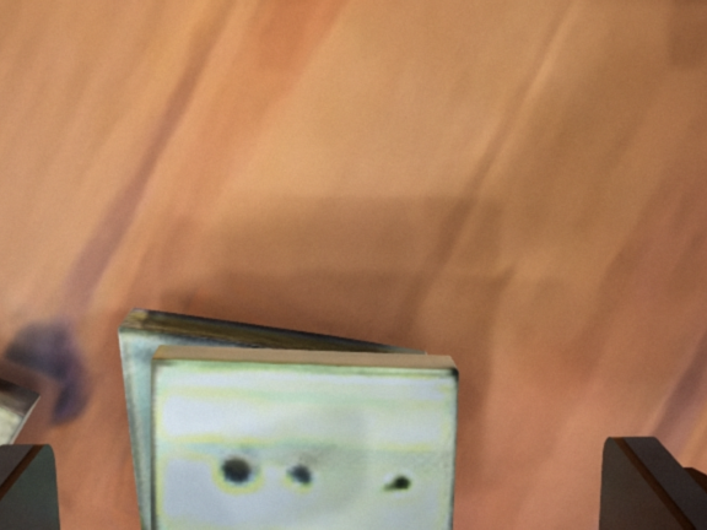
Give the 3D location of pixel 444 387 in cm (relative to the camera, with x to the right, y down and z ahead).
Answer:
(1.9, 2.5, 19.2)

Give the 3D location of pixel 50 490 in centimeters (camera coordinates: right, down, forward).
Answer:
(-4.6, 3.4, 14.0)

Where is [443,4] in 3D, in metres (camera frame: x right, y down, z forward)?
(0.021, -0.060, 0.211)

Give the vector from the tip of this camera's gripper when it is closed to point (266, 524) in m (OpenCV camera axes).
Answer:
(-0.015, 0.020, 0.047)

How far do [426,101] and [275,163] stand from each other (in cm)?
3.8

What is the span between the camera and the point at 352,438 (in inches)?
7.63

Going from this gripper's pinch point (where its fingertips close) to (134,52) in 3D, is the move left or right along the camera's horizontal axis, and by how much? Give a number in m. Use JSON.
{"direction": "left", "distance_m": 0.047}

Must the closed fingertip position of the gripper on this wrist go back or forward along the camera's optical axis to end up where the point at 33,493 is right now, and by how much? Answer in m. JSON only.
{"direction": "back", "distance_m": 0.018}

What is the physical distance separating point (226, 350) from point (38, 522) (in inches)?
2.73

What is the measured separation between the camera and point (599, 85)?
21.5 cm

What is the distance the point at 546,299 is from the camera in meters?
0.225

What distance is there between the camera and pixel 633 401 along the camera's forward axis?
23.0 cm

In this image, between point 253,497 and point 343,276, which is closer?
point 253,497

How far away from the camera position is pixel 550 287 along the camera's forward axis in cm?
22.4

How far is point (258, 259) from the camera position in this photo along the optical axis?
22.2 cm

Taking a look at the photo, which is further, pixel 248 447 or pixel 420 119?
pixel 420 119

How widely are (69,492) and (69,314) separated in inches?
1.83

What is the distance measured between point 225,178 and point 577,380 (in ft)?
0.327

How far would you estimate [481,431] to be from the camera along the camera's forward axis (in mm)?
231

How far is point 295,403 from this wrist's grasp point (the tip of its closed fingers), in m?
0.043

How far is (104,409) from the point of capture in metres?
0.228

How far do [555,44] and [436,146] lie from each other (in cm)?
3.6

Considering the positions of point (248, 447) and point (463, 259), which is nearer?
point (248, 447)

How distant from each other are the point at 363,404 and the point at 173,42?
0.093 metres

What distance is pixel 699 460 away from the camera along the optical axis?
0.766ft
